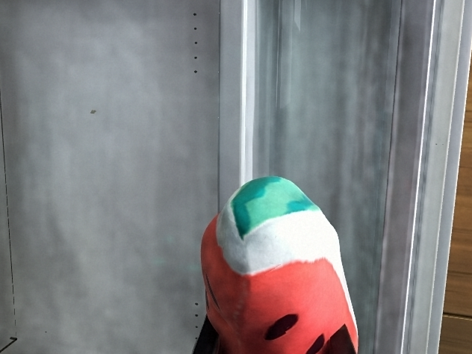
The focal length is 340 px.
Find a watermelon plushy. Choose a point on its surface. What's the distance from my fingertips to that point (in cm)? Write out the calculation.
Where the fingertips would meet: pixel (273, 332), depth: about 12.8 cm
Watermelon plushy: pixel (258, 286), depth: about 8.1 cm
Forward = object depth - fingertip depth = 8.1 - 12.8 = -4.7 cm
Right of the fingertips: about -0.3 cm
Down from the fingertips: about -3.8 cm
Distance = sqrt(forward^2 + right^2 + down^2) = sqrt((-4.7)^2 + (-0.3)^2 + (-3.8)^2) = 6.1 cm
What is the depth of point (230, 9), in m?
0.190
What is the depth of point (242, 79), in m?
0.195
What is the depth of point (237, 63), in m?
0.194
